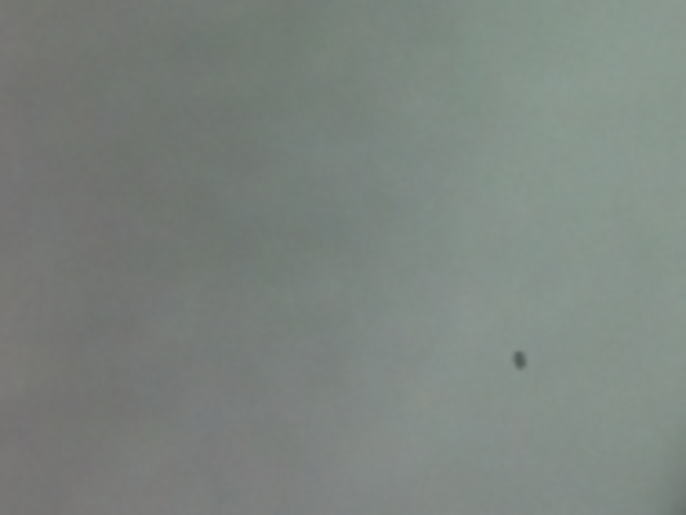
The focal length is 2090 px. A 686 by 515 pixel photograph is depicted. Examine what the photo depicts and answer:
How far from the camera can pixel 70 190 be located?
0.252 meters

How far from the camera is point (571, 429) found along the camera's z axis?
237mm

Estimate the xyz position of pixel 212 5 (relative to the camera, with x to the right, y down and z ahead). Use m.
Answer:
(-0.016, -0.031, 0.256)

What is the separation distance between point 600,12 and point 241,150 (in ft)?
0.151

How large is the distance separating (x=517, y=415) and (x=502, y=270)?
17 mm

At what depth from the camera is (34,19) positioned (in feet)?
0.846

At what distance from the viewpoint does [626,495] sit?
23.4 centimetres

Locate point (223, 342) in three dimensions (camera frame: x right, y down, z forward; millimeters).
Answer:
(-14, 10, 245)

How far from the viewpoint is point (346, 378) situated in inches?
9.52

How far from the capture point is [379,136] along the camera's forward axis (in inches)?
9.79

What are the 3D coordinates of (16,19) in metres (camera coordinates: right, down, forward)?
(-0.040, -0.029, 0.258)

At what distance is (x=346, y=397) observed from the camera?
241 millimetres

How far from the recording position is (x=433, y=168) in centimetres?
24.7

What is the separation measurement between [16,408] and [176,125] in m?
0.038

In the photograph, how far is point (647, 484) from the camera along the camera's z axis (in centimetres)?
23.4
